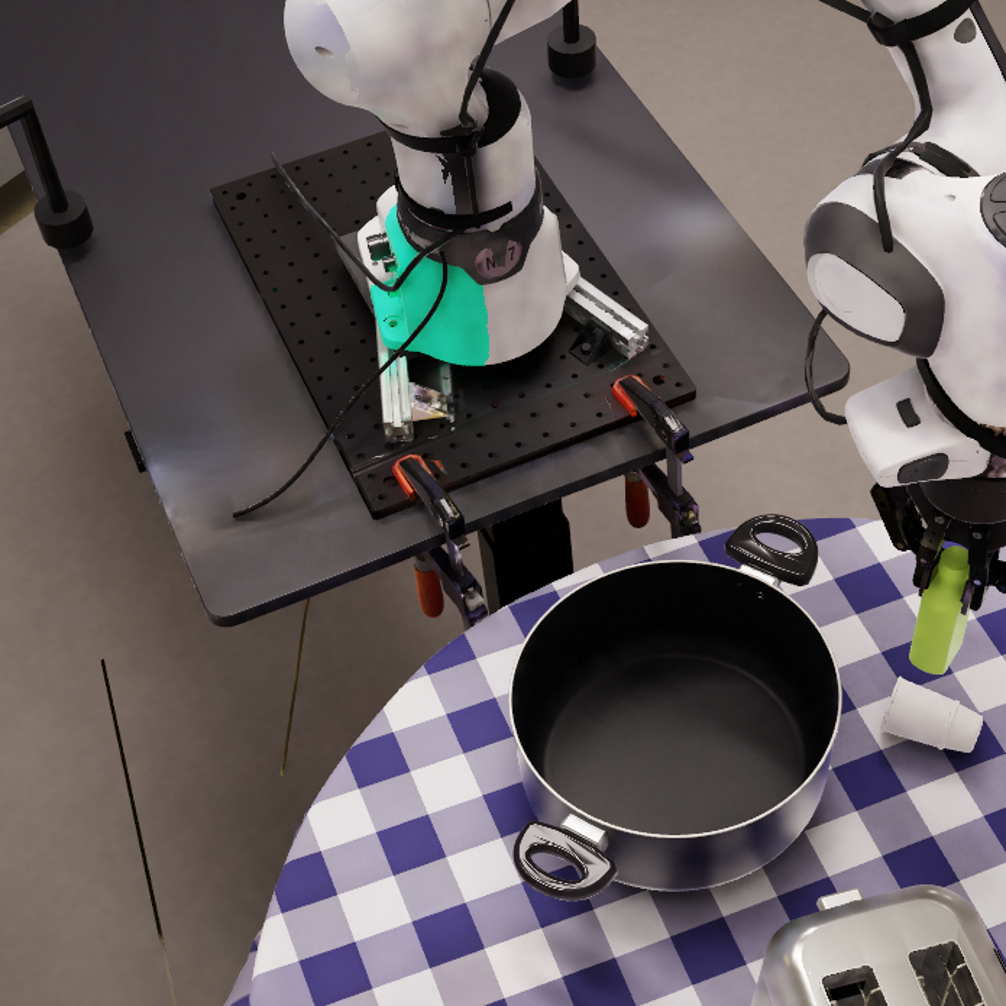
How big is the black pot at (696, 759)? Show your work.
True size ≈ 25.1 cm
Opposite edges: (511, 721), (842, 692)
Apparent size = √((842 - 511)² + (721 - 692)²) = 332 px
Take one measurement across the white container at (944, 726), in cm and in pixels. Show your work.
True size ≈ 7.1 cm
Opposite edges: (888, 703), (976, 739)
Apparent size = √((976 - 888)² + (739 - 703)²) = 95 px
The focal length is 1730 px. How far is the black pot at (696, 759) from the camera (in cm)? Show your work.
Distance = focal length × true size / apparent size = 1730 × 25.1 / 332 = 130.8 cm
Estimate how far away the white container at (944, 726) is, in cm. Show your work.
Distance = focal length × true size / apparent size = 1730 × 7.1 / 95 = 129.3 cm
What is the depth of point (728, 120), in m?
3.037
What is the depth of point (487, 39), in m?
1.210
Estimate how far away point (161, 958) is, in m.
2.144
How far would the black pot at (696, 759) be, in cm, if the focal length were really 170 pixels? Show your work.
Distance = focal length × true size / apparent size = 170 × 25.1 / 332 = 12.9 cm
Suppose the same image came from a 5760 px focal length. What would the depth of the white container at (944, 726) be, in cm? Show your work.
Distance = focal length × true size / apparent size = 5760 × 7.1 / 95 = 430.5 cm
